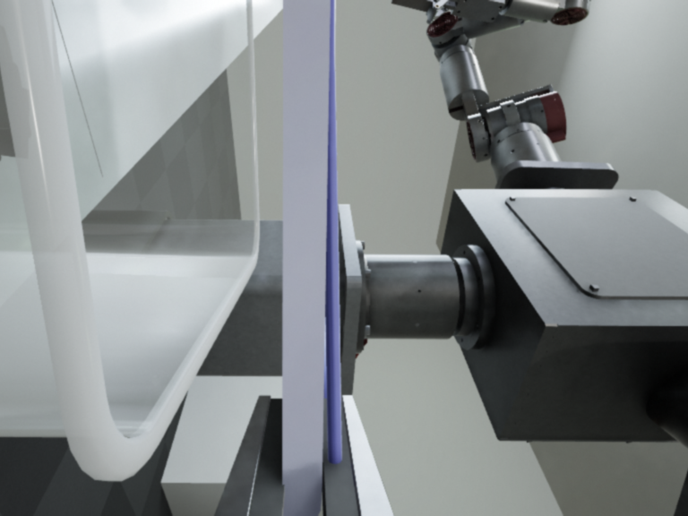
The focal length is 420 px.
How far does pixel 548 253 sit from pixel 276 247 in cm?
28.6

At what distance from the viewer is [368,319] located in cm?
46.4

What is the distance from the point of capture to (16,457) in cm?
129.3

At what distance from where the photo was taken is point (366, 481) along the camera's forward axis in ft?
0.358

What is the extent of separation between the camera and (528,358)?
0.392m

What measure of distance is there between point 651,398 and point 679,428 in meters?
0.032

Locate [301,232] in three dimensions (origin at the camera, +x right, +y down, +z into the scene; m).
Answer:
(-0.011, -0.006, 0.106)

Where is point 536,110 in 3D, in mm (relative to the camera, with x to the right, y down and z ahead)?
(344, -266, 794)

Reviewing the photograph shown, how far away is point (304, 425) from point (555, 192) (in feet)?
1.908

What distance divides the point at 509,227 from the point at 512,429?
0.720 feet

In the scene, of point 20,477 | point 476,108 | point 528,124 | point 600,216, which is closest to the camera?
point 600,216

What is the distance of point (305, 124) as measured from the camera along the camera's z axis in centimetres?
10.5

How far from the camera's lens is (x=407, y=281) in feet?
1.533

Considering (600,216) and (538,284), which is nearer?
(538,284)

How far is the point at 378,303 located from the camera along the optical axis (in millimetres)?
460

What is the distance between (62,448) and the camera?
5.075 feet

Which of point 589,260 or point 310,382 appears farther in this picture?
point 589,260

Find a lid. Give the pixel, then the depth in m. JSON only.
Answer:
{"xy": [301, 193], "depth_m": 0.106}
